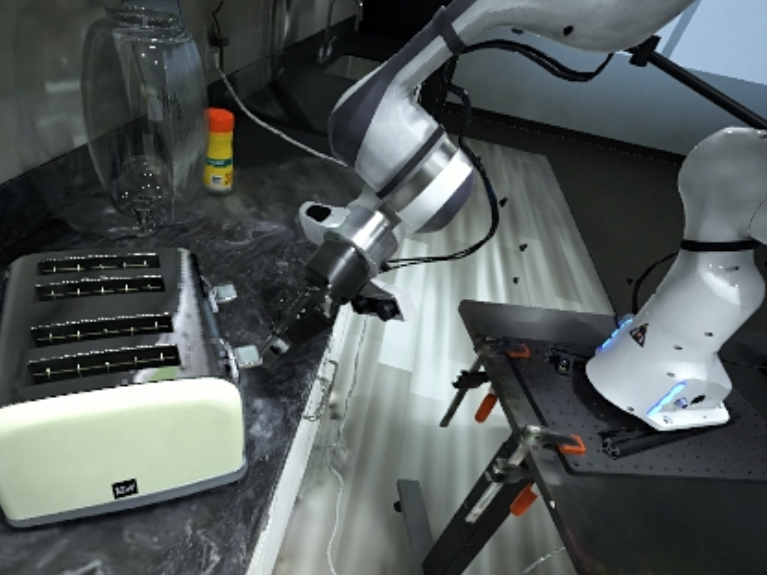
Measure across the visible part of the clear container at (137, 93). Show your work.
True size ≈ 23.9 cm
Opposite edges: (83, 123), (210, 111)
Size in pixels = √((210 - 83)² + (123 - 111)²) = 128 px
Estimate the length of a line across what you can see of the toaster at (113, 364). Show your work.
True size ≈ 30.0 cm
Opposite edges: (94, 249), (137, 506)
Size in pixels = √((137 - 94)² + (506 - 249)²) = 261 px
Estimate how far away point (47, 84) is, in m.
0.83
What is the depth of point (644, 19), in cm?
37.9
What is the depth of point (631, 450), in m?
0.71
